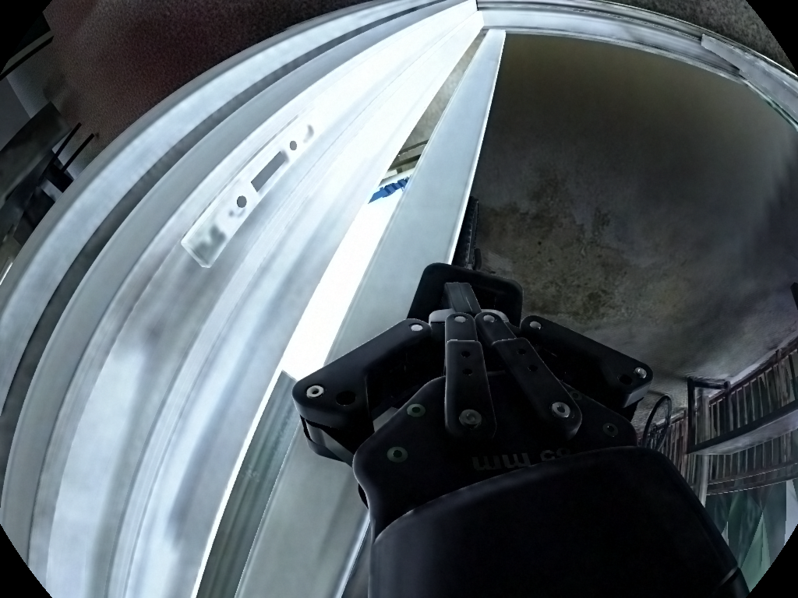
Given point x=455, y=171 and point x=432, y=155, the closer one to the gripper is point x=455, y=171.
Along the gripper's own axes, point x=299, y=50 is offset from the fingertips by 0.108 meters left, 0.168 meters up and 0.095 meters forward.
